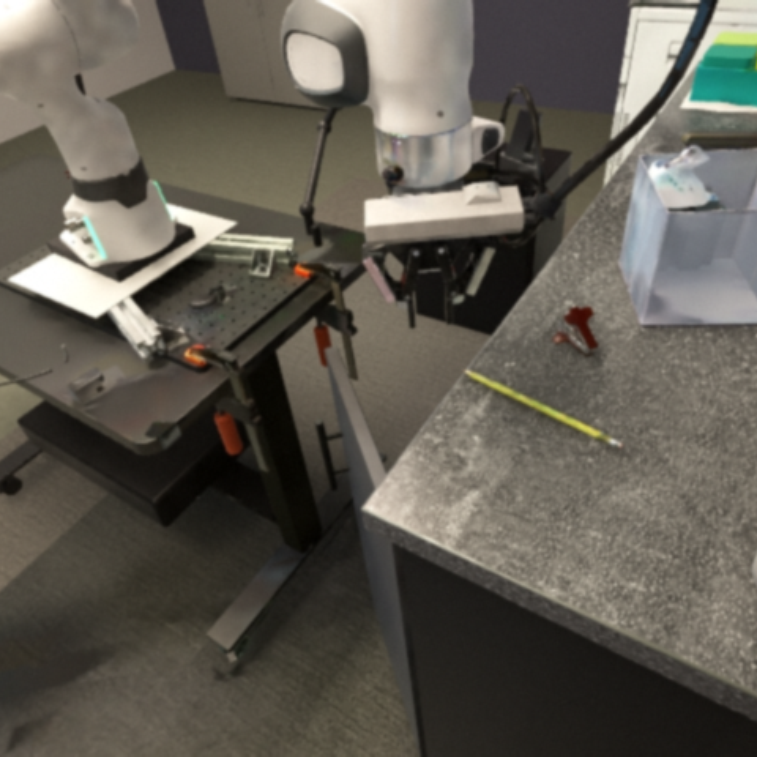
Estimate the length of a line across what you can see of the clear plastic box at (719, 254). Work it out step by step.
Actual size: about 21.5 cm
Endpoints: (719, 151), (719, 326)
Size in the image = 326 - 151 = 175 px
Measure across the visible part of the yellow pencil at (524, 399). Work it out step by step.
Actual size: about 19.2 cm
Endpoints: (462, 369), (621, 446)
Size in the image = sqrt((621 - 462)^2 + (446 - 369)^2) = 177 px
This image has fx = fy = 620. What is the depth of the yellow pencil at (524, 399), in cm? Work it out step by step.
Depth = focal length * actual size / size in the image = 620 * 19.2 / 177 = 67.3 cm
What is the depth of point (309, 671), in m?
1.339
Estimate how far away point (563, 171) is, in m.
1.856
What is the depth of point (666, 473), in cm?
59.0
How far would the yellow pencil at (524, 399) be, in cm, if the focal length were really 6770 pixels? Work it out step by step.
Depth = focal length * actual size / size in the image = 6770 * 19.2 / 177 = 734.4 cm
